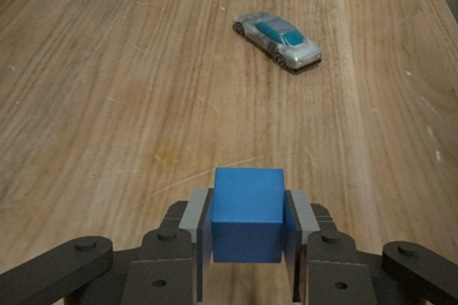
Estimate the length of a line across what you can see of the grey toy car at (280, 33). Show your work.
Real size ≈ 2.9 cm
Endpoints: (268, 51), (289, 23)
Size in the image = √((289 - 268)² + (51 - 23)²) = 35 px
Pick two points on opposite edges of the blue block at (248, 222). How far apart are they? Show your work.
Real size ≈ 3.5 cm
Endpoints: (248, 262), (249, 168)
Size in the image = √((249 - 248)² + (262 - 168)²) = 94 px
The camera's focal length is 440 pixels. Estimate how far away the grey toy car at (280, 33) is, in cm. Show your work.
Depth = focal length × real size / size in the image = 440 × 2.9 / 35 = 36.5 cm
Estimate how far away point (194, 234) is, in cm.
11.8
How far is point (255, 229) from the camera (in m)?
0.148
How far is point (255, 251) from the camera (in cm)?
15.7
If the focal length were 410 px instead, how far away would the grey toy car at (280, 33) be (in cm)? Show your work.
Depth = focal length × real size / size in the image = 410 × 2.9 / 35 = 34.0 cm
